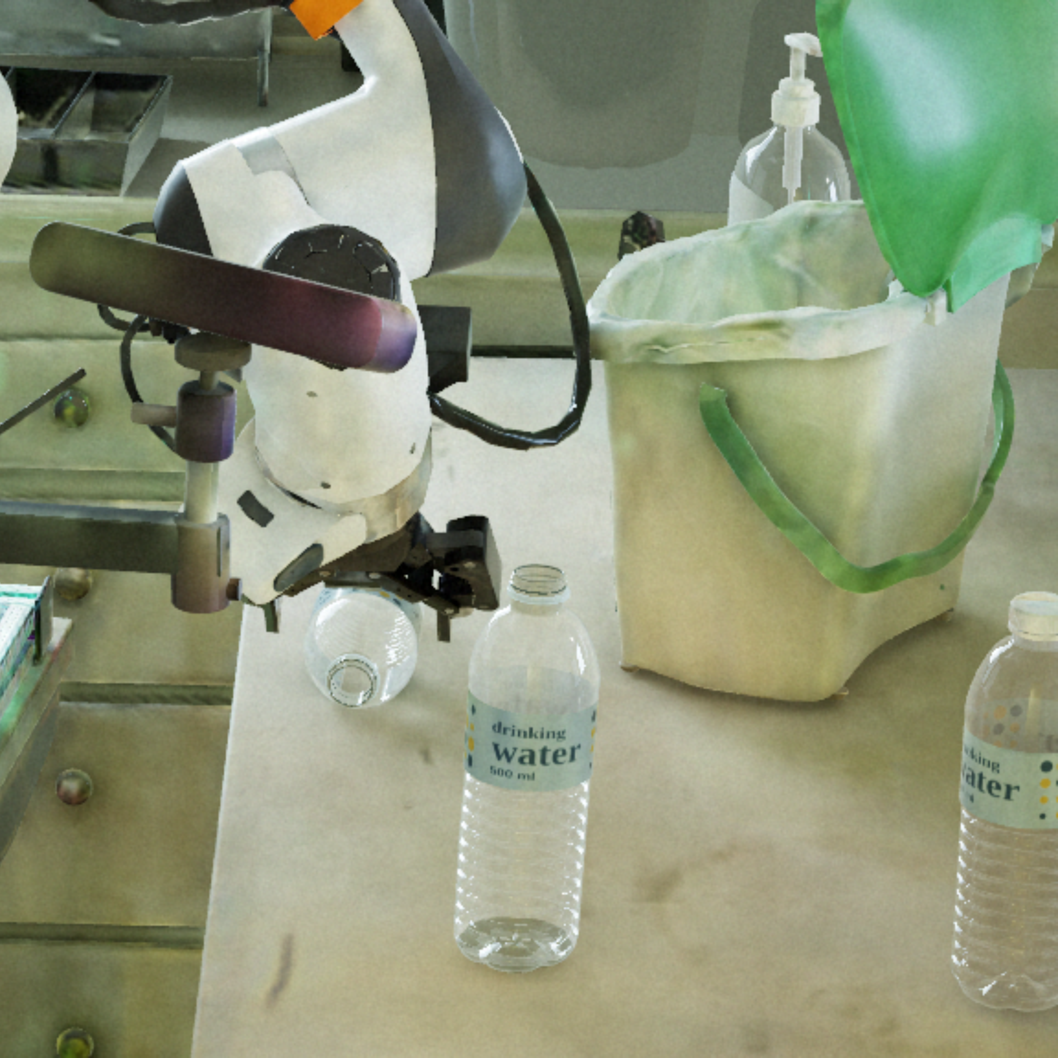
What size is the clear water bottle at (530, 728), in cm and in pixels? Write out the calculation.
Real span ≈ 19.2 cm
Edges: (516, 973), (541, 563)
Span in pixels = √((541 - 516)² + (973 - 563)²) = 411 px
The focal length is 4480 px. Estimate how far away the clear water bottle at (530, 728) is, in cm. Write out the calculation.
Distance = focal length × real span / span in pixels = 4480 × 19.2 / 411 = 209.3 cm
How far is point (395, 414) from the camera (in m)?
2.135
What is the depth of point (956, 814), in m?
2.279
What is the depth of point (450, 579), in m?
2.352
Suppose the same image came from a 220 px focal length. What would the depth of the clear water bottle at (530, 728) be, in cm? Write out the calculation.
Distance = focal length × real span / span in pixels = 220 × 19.2 / 411 = 10.3 cm
